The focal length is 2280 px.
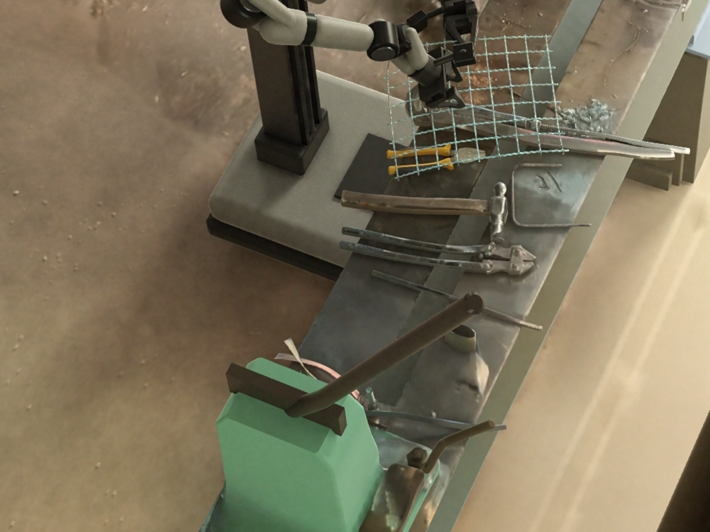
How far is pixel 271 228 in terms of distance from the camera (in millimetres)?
5463

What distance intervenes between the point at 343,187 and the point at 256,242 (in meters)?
0.26

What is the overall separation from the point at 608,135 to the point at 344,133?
1070mm

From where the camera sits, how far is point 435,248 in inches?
179.00

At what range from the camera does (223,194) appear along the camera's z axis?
5500mm

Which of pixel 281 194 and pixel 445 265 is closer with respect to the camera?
pixel 445 265

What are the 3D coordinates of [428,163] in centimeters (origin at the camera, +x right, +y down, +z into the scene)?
(14.9, -20.8, 464.6)

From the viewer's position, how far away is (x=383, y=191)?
546.9cm

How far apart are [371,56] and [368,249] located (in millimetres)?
397

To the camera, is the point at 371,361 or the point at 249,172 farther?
the point at 249,172

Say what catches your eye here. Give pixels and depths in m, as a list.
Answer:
- bolt cutters (514, 265): 4.507 m
- straight metal rod (381, 276): 4.529 m
- wooden handled hammer (383, 204): 4.598 m
- long thin band (435, 421): 4.348 m

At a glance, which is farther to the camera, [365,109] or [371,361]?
[365,109]

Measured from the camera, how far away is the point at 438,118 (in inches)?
184.44

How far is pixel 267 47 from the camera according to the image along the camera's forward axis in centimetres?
513.9

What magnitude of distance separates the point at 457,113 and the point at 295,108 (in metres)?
0.71

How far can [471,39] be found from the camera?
465.7cm

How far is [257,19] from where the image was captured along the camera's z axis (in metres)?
4.29

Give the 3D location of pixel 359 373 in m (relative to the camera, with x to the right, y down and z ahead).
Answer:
(0.007, 0.172, 3.658)
